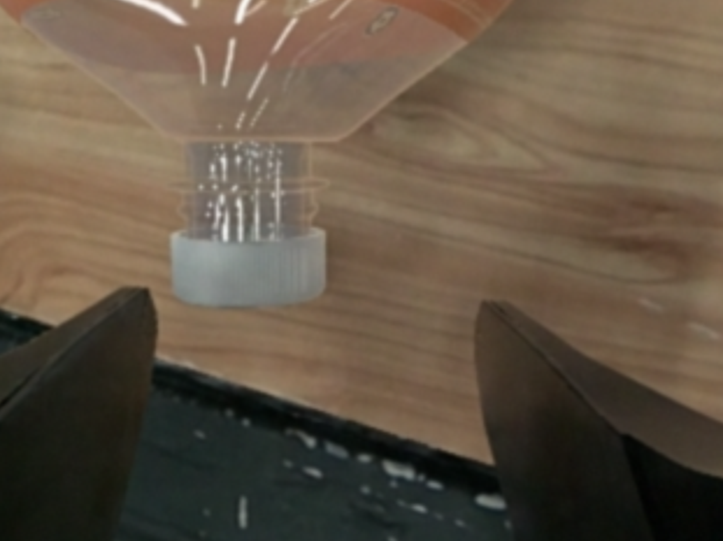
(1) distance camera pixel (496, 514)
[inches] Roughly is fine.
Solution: Estimated at 7 in.
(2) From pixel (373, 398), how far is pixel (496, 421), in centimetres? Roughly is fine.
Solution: ~6 cm
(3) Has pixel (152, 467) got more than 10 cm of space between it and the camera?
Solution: Yes
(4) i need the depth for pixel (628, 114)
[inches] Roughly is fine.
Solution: Around 6 in.
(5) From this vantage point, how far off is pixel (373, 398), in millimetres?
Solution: It's roughly 186 mm from the lens.
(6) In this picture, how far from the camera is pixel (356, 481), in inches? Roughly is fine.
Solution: 7 in.
